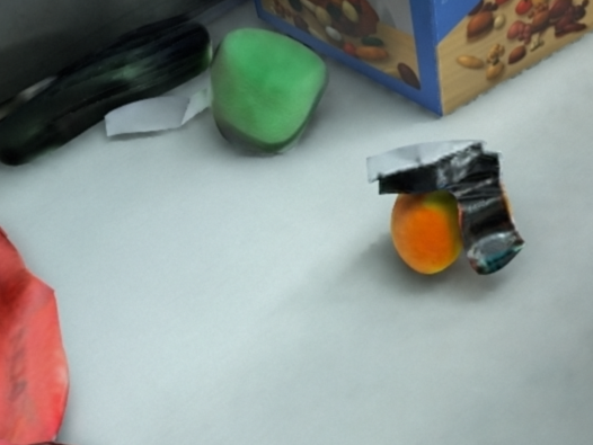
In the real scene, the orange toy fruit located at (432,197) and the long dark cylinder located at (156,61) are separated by 272 millimetres, point to point.
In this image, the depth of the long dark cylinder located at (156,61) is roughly 607 millimetres.
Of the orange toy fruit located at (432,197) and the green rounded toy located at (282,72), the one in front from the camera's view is the orange toy fruit.
